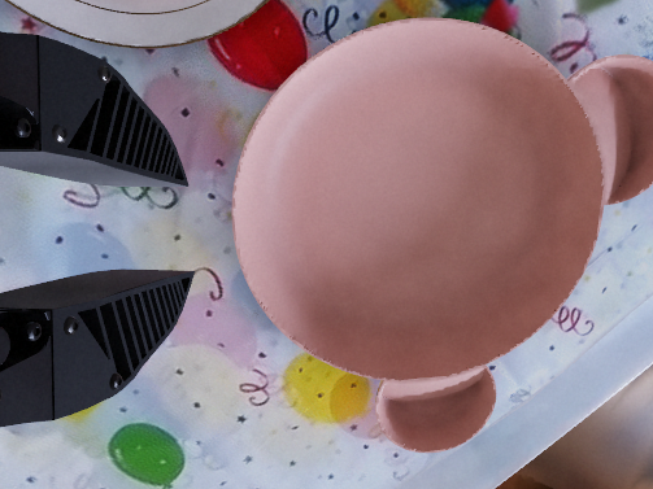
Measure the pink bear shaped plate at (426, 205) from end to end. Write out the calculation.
Actual size ≈ 17.8 cm
Edges: (311, 355), (530, 46)
Size in pixels = sqrt((530 - 311)^2 + (355 - 46)^2) = 379 px
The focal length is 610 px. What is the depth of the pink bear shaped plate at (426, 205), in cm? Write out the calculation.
Depth = focal length * actual size / size in pixels = 610 * 17.8 / 379 = 28.6 cm
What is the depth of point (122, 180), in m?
0.165
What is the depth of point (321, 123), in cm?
28.7
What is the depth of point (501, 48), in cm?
27.1
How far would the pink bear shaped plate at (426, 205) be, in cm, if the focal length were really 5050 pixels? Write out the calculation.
Depth = focal length * actual size / size in pixels = 5050 * 17.8 / 379 = 237.2 cm
